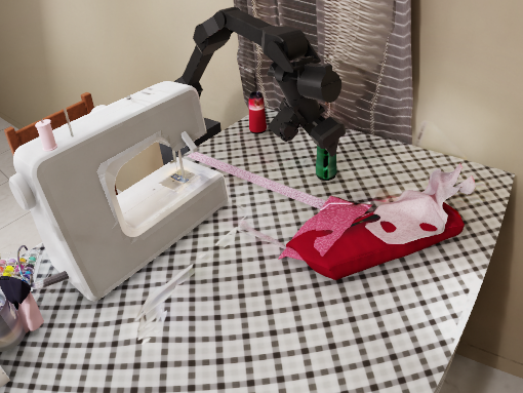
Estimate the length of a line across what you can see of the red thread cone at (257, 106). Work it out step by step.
True size ~ 11.9 cm
Opposite edges: (257, 91), (257, 134)
Size in the image = 134 - 91 = 43 px
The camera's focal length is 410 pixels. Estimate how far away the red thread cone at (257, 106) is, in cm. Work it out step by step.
Distance from the camera = focal length * true size / size in the image = 410 * 11.9 / 43 = 113.5 cm
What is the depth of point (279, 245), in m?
0.742
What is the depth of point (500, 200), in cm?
74.5
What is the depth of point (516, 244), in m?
0.881
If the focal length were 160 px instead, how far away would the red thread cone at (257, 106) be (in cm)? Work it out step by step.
Distance from the camera = focal length * true size / size in the image = 160 * 11.9 / 43 = 44.3 cm
